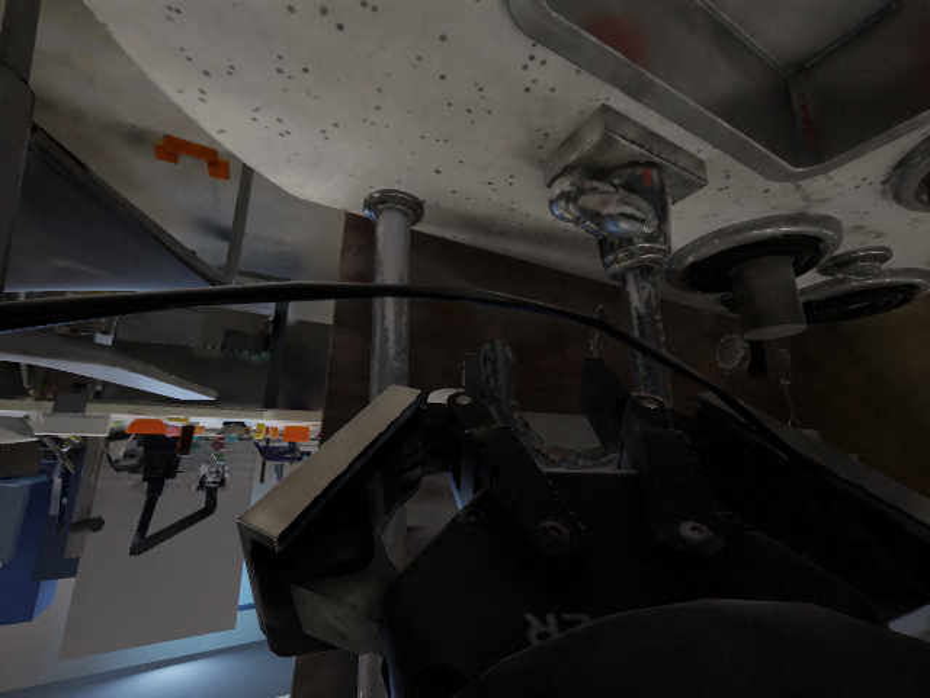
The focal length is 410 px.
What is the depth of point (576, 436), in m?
0.33
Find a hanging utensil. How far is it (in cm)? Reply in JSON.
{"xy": [730, 345], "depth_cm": 41.7}
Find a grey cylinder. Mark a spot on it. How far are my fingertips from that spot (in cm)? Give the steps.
Where the fingertips would meet: at (530, 371), depth ≈ 17.1 cm
Grey cylinder: at (772, 309), depth ≈ 32.9 cm
Ahead = object depth − fingertip depth = 32.9 − 17.1 = 15.8 cm
Right of the fingertips ≈ 21.9 cm
Down from the fingertips ≈ -4.1 cm
Total distance = √(ahead² + right² + down²) = √(15.8² + 21.9² + (-4.1)²) = 27.3 cm
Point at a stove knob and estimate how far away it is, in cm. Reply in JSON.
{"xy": [858, 266], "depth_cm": 37.7}
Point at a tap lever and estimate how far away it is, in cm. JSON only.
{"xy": [596, 205], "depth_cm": 19.5}
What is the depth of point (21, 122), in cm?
38.4
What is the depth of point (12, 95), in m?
0.38
